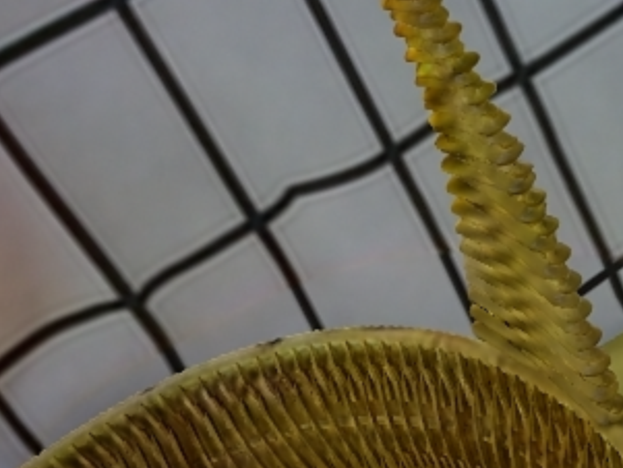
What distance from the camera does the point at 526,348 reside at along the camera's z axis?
21.9 centimetres

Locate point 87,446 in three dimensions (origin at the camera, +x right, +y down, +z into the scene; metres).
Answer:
(-0.069, 0.066, 0.306)

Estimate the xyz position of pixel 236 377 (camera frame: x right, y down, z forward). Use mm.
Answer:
(-22, 45, 298)

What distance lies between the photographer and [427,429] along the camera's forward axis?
268 millimetres

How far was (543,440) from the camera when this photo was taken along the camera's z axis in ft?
0.766

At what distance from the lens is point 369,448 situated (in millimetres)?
286

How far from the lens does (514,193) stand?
0.180 meters

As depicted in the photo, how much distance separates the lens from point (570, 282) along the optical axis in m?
0.187

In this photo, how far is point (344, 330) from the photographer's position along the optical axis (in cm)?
27.4

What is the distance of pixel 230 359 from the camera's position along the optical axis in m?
0.294

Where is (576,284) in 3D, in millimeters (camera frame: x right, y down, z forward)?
(54, 10, 187)

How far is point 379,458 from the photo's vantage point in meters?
0.287

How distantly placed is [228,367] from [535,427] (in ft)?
0.338
